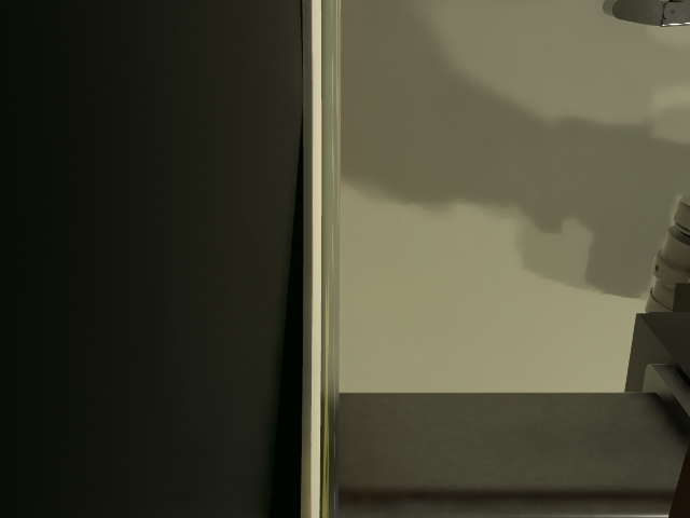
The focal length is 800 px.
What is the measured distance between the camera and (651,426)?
513 mm

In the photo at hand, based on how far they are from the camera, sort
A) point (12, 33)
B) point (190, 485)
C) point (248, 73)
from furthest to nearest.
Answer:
point (248, 73) > point (190, 485) > point (12, 33)

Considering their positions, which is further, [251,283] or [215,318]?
[251,283]

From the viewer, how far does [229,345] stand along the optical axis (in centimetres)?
9.2

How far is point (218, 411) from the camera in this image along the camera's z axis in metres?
0.084

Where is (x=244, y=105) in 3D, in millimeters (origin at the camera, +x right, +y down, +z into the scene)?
(-13, -20, 105)

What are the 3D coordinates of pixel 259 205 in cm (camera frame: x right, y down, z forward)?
(-1.3, -0.8, 12.5)

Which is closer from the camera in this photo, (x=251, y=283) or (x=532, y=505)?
(x=251, y=283)

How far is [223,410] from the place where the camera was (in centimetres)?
8.8

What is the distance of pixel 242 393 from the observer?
0.340ft

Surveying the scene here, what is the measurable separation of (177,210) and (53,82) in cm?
2.7

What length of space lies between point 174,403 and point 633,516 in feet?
1.470

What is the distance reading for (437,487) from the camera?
0.457 metres

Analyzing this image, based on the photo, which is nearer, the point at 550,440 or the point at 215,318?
the point at 215,318

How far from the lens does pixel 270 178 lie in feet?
0.470

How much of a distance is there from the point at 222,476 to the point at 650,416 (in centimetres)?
49.4

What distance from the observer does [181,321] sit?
64 mm

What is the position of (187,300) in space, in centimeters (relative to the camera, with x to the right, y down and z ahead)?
(-1.3, 0.3, 6.7)

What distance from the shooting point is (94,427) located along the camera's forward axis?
1.64 inches

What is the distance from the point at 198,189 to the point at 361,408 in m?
0.473

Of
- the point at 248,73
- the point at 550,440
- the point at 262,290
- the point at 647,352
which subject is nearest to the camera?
the point at 248,73

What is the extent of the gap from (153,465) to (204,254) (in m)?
0.025

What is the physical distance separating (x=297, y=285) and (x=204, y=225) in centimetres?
11.8
